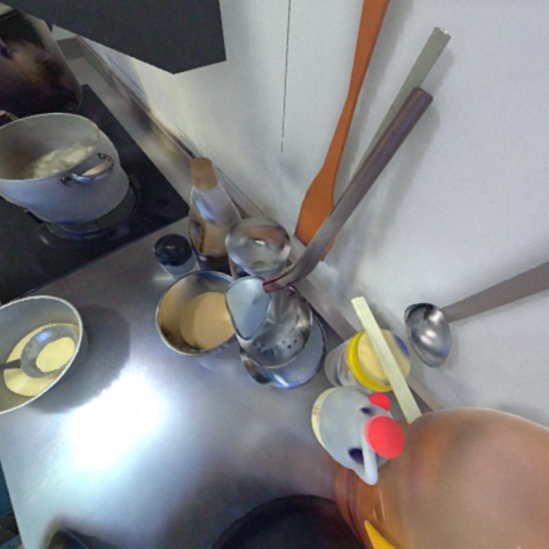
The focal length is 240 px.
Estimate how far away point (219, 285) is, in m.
0.488
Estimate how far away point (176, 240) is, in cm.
44.4
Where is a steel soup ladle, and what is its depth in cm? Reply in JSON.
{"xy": [427, 320], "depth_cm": 25.9}
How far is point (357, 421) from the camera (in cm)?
25.5
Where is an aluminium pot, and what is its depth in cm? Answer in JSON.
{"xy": [63, 164], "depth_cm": 53.0}
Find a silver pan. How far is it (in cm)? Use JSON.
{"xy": [14, 388], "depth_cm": 39.0}
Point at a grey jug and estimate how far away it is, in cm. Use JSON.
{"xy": [340, 421], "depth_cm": 27.7}
